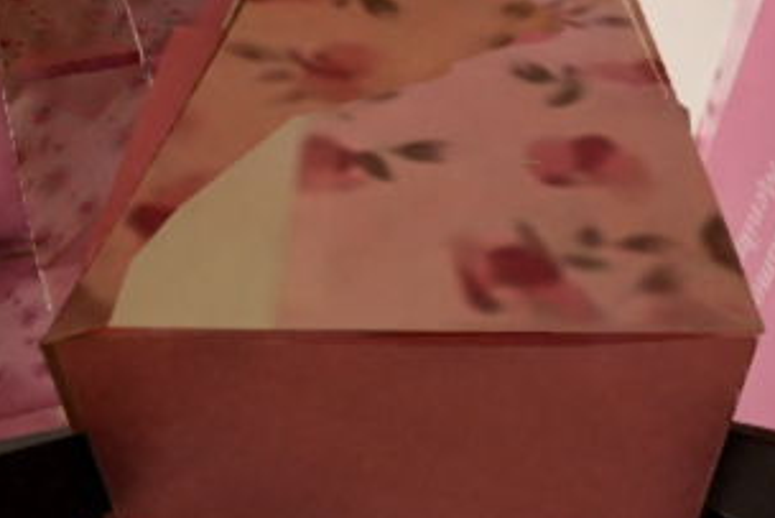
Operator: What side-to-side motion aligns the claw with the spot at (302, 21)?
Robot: 17 mm to the left
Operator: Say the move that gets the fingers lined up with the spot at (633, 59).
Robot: 30 mm to the right and 50 mm up
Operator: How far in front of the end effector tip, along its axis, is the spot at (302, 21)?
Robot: roughly 27 mm
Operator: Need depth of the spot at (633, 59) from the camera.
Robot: roughly 133 mm
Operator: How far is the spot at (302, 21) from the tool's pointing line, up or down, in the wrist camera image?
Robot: 55 mm up
